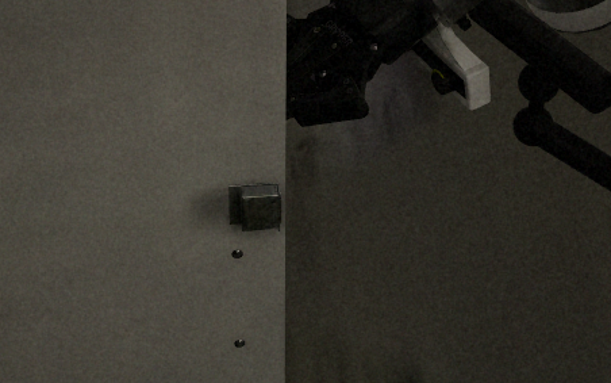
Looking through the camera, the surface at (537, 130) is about 152 centimeters away.
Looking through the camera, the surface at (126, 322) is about 138 centimeters away.
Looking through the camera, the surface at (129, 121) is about 125 centimeters away.
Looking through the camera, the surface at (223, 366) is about 143 centimeters away.
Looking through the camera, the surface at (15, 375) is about 141 centimeters away.
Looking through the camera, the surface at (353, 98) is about 128 centimeters away.
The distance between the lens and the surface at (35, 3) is 117 centimeters.
